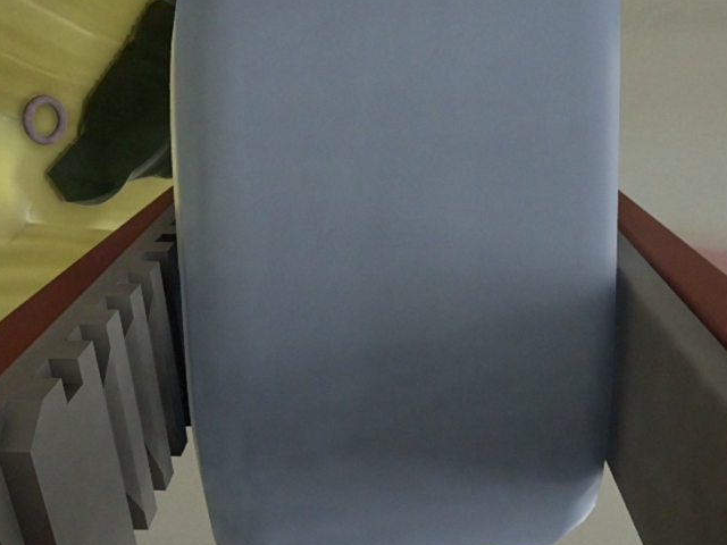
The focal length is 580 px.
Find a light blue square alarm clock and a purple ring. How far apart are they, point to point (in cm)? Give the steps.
Light blue square alarm clock: pixel (474, 6), depth ≈ 4.6 cm
Purple ring: pixel (34, 135), depth ≈ 46.2 cm
Difference in the image plane ≈ 27.8 cm
Depth difference = 46.2 − 4.6 = 41.6 cm
Distance = √(difference in the image plane² + depth difference²) = √(27.8² + 41.6²) = 50.0 cm
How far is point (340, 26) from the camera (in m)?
0.046
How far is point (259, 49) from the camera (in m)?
0.047
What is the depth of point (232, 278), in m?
0.049
